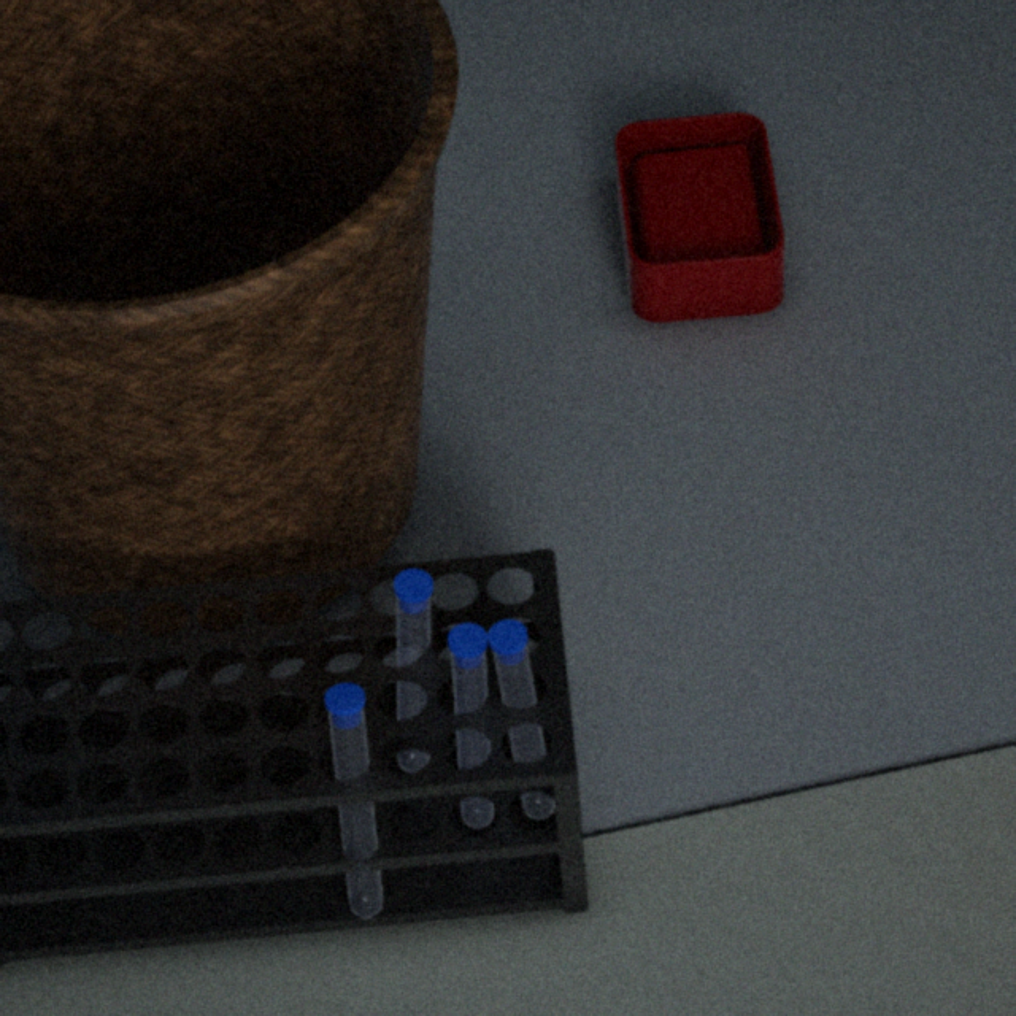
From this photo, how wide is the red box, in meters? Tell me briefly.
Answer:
Around 0.08 meters, I'd say.
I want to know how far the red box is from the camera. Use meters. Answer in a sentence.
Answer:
I'd estimate 1.59 meters.
